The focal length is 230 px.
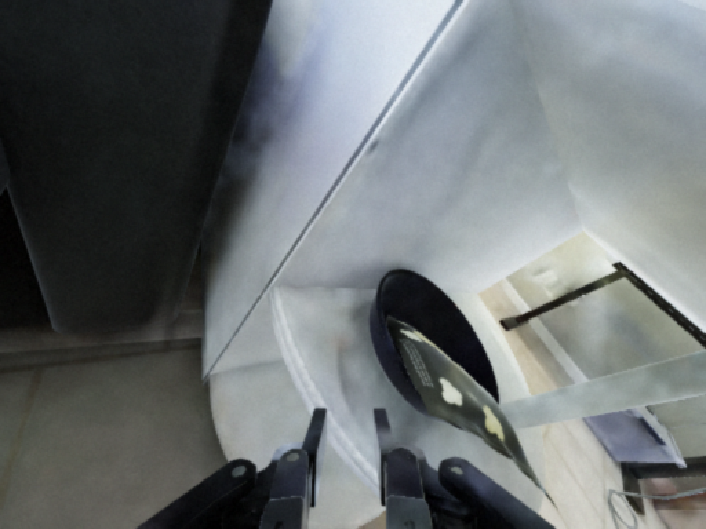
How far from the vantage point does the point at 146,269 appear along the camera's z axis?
311mm

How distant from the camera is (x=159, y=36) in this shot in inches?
6.07

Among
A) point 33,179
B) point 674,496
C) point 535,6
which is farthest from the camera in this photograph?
point 674,496

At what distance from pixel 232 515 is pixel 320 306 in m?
0.18

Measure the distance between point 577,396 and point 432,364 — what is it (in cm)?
20.8

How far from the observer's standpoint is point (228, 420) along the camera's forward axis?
358 millimetres

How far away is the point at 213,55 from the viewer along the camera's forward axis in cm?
17.0

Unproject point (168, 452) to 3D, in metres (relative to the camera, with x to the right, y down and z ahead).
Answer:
(-0.281, 0.287, 0.345)

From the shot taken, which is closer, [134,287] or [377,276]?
[377,276]

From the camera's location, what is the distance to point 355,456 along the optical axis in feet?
0.59

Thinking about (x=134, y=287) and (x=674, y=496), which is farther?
(x=674, y=496)

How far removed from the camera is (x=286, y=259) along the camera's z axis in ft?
0.71

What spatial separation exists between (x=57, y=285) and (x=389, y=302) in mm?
418

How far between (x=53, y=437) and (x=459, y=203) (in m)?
0.58

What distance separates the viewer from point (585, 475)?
1.02 meters

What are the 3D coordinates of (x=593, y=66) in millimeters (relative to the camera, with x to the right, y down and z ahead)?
(104, -85, 98)

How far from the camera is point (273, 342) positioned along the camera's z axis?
36.2 cm
